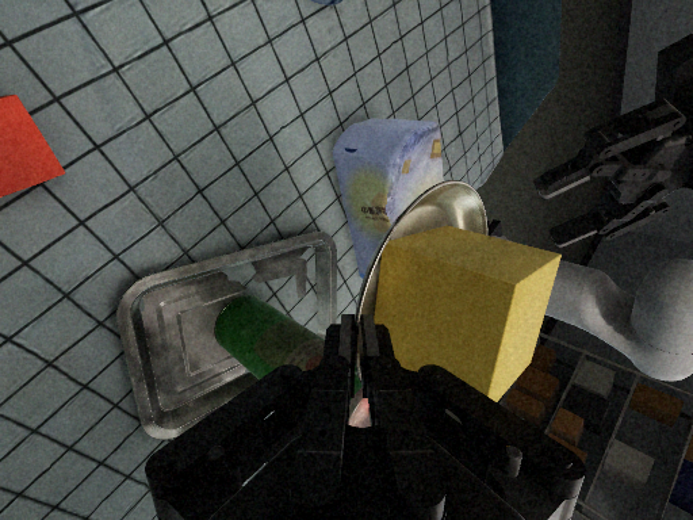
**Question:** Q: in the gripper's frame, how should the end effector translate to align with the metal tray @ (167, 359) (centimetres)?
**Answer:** left: 18.5 cm and down: 12.9 cm

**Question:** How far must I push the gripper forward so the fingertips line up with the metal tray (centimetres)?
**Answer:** about 15.7 cm

